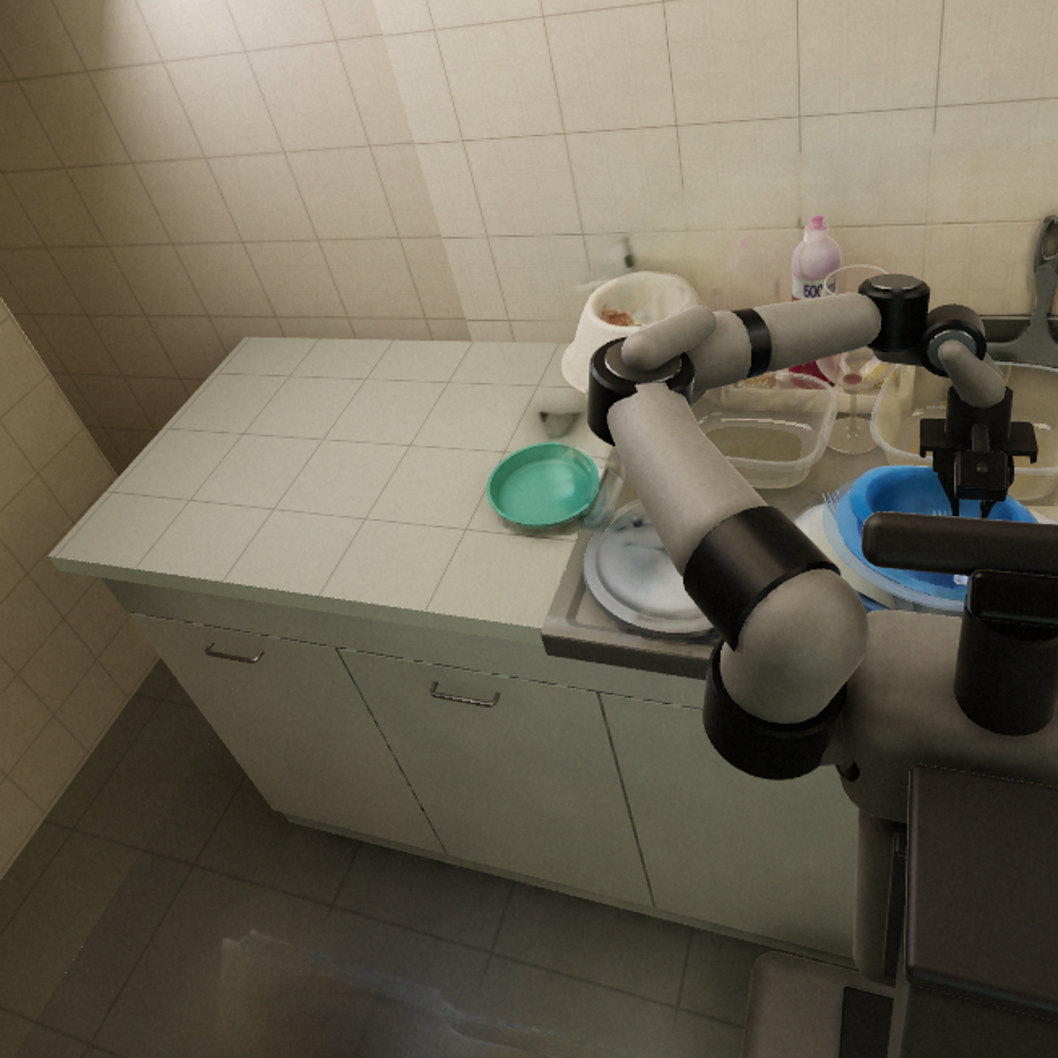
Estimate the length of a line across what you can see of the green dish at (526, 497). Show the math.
True size ~ 15.4 cm
Edge pixels: (487, 485), (598, 485)
Size in the image = 598 - 487 = 111 px
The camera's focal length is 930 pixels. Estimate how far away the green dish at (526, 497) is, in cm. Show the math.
Distance from the camera = focal length * true size / size in the image = 930 * 15.4 / 111 = 129.0 cm
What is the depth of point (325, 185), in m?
1.508
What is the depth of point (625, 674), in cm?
119.2
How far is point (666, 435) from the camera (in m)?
0.699
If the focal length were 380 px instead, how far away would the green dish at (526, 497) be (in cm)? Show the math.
Distance from the camera = focal length * true size / size in the image = 380 * 15.4 / 111 = 52.7 cm
